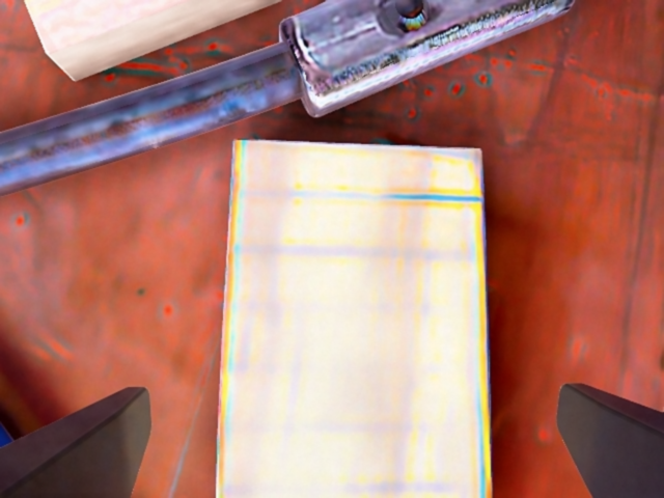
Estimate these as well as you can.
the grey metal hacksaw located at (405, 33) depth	6 inches
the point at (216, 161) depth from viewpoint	6 inches
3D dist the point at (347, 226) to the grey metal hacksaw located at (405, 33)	2 inches
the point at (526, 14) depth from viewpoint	6 inches
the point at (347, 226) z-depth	6 inches
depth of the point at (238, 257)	6 inches
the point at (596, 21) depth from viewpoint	7 inches
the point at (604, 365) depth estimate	6 inches
